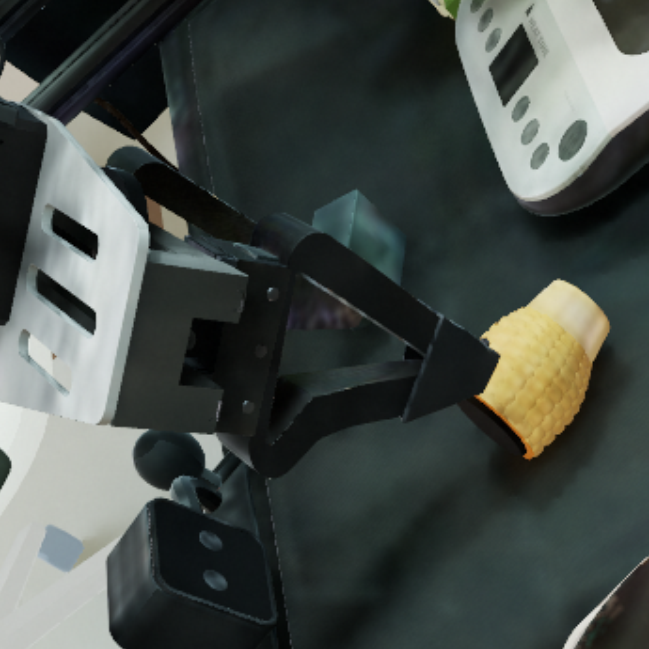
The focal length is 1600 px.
Which is farther out, point (441, 151) or point (316, 251)?
=> point (441, 151)
depth from camera for point (316, 179)
Measure in inches. No need to be exact.
=> around 26 inches
For this image, determine the depth of point (283, 318). Measure in inches. No need to be exact.
=> around 14 inches
which is nearer, point (117, 420) or point (567, 420)
=> point (117, 420)
Camera distance of point (288, 625)? Measure in inches. No need to be exact.
=> around 20 inches
